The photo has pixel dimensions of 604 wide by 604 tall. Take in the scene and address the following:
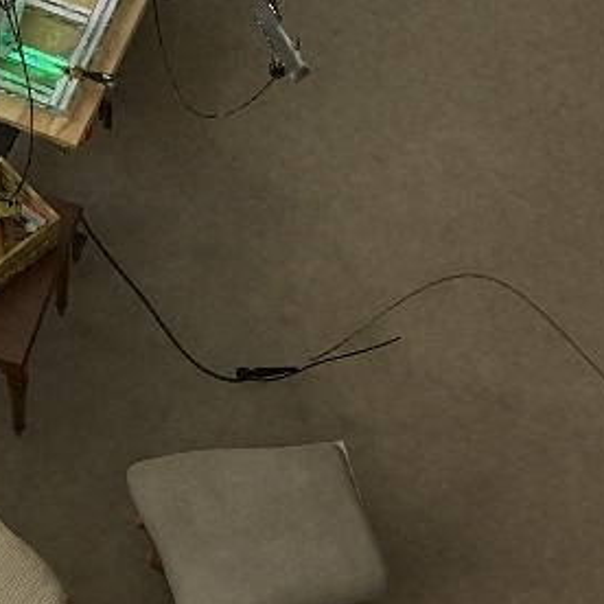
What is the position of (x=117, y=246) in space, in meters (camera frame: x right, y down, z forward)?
(-0.470, -0.141, 4.014)

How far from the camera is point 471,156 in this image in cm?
425.7

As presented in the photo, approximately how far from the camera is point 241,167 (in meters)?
4.15

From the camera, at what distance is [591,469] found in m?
3.97

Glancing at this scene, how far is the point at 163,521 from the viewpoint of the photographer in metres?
3.35

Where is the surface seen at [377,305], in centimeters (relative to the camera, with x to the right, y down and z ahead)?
(18.9, 0.7, 405.6)

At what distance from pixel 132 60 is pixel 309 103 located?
491 millimetres

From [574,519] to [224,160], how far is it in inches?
49.34

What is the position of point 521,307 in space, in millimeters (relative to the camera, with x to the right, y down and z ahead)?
(556, 12, 4111)

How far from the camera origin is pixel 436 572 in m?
3.82

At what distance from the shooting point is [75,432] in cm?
381.5

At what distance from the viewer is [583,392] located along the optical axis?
4.05m

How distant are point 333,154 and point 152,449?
3.104 feet

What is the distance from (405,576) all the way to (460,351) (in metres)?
0.59

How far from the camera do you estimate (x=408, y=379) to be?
3991mm

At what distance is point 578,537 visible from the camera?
12.804ft

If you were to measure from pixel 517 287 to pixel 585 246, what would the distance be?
22.5 cm
